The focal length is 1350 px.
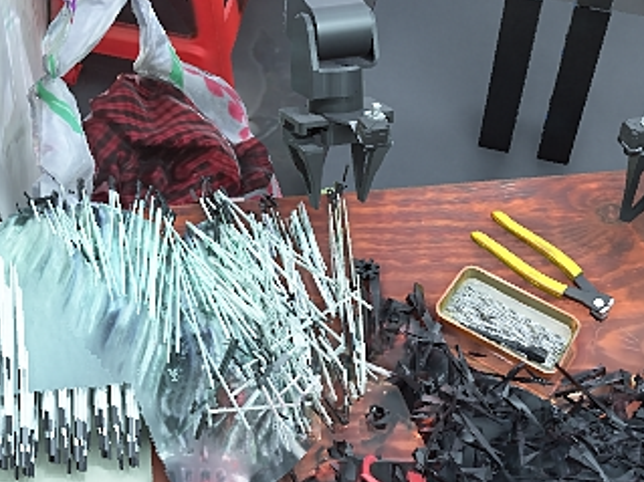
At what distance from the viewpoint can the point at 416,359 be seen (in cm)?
139.7

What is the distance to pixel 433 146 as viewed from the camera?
2170mm

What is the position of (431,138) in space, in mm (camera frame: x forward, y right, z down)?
(2179, 174, -165)

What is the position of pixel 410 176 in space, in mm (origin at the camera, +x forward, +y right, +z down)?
(2138, 139, -101)

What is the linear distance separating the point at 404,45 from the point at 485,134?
0.806ft

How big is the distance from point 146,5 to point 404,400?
71.3 centimetres

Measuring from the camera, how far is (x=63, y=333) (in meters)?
1.369

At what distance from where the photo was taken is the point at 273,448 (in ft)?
4.355

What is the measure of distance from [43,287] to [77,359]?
8.8 cm

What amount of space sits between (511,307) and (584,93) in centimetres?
65.9

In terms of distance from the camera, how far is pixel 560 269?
146.6 cm

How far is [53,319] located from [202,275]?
16.1 centimetres

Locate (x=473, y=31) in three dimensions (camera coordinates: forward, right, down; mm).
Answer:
(2302, 254, -353)

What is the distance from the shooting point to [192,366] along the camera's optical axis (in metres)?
1.348

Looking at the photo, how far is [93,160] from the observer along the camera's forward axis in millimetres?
1788

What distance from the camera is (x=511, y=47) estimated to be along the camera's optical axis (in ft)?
6.441

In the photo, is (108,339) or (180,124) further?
(180,124)

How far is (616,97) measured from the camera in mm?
2227

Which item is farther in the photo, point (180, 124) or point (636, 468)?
point (180, 124)

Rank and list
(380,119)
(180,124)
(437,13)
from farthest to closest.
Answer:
(437,13) > (180,124) > (380,119)

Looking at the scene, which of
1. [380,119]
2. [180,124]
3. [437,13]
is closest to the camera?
[380,119]

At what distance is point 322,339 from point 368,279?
0.116 metres
